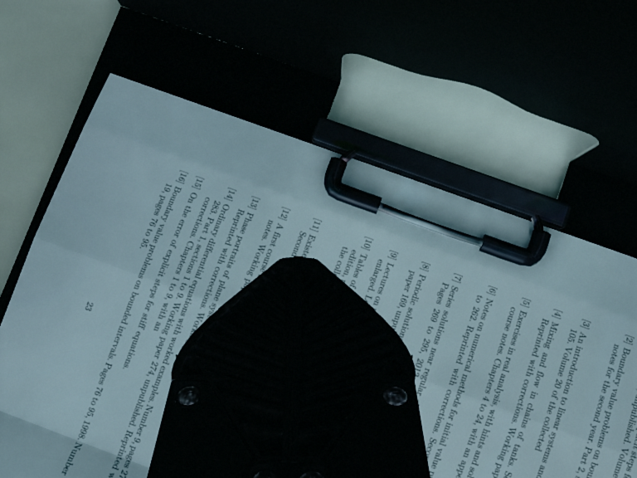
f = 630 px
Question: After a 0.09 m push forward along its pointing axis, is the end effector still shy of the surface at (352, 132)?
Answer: yes

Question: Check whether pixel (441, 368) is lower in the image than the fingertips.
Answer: Yes.

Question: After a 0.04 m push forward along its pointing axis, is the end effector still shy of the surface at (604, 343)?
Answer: yes

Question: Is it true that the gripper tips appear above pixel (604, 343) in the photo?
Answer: Yes.

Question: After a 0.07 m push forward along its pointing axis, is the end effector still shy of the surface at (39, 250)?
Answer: yes

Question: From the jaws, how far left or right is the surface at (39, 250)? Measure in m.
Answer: Estimate: 0.120 m to the left.

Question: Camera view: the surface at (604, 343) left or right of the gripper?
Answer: Easy: right.

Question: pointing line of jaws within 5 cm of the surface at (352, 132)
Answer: yes

